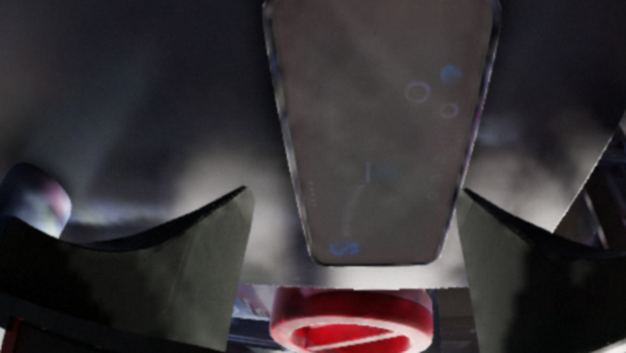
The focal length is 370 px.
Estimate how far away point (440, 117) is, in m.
0.138
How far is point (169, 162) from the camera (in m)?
0.167
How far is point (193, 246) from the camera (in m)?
0.096
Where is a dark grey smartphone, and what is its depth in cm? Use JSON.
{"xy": [411, 42], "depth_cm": 11.5}
